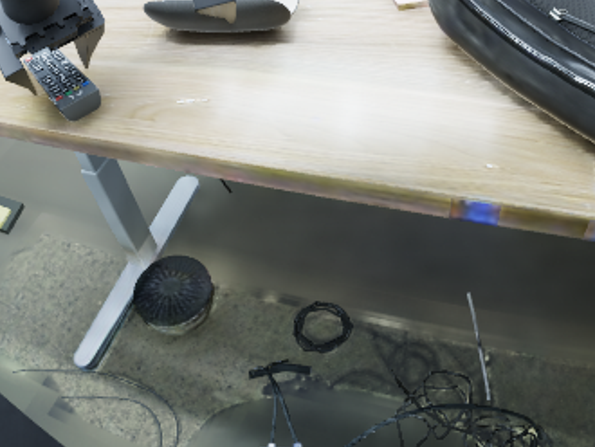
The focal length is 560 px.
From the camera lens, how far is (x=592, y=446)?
1023 mm

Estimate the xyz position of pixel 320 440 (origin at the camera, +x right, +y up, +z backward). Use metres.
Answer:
(0.055, -0.459, -1.131)

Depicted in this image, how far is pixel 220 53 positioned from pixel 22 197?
1.471m

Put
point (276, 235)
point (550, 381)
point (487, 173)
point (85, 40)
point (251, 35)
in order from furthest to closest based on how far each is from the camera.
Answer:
point (276, 235) > point (550, 381) > point (251, 35) > point (85, 40) > point (487, 173)

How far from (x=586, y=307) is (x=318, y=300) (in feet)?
2.175

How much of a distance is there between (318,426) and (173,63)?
87.0 centimetres

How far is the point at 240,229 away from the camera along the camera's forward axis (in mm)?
1546

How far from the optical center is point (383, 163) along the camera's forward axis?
0.413 meters

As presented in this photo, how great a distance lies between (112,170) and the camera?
1.239 meters

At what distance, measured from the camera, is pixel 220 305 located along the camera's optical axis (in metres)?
1.387

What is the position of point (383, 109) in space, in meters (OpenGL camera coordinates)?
(0.072, 0.093, -0.455)

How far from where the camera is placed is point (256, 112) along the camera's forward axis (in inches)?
18.59

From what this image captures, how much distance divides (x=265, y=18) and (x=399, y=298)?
942 millimetres

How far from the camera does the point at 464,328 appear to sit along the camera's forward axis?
126.1 cm

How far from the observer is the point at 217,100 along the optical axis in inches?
19.37

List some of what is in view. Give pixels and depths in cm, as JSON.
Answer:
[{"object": "black tv remote", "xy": [51, 78], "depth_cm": 52.6}]

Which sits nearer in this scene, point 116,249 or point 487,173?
point 487,173

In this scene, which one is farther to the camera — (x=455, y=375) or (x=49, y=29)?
(x=455, y=375)
